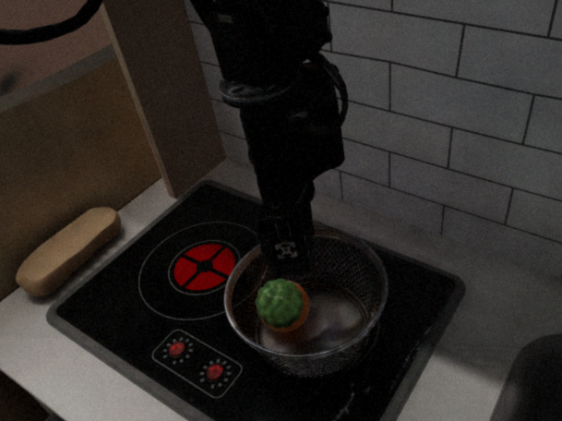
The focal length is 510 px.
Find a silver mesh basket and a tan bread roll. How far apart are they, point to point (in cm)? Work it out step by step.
Silver mesh basket: at (331, 328), depth ~ 37.0 cm
Tan bread roll: at (93, 224), depth ~ 44.5 cm
Difference across the image ~ 22.0 cm
Depth difference = 44.5 - 37.0 = 7.5 cm
Total distance = sqrt(difference across the image**2 + depth difference**2) = sqrt(22.0**2 + 7.5**2) = 23.2 cm
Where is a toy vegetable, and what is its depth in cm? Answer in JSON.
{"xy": [280, 294], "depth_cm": 33.2}
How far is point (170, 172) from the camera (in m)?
0.48
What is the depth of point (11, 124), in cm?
38.4
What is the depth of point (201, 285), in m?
0.41
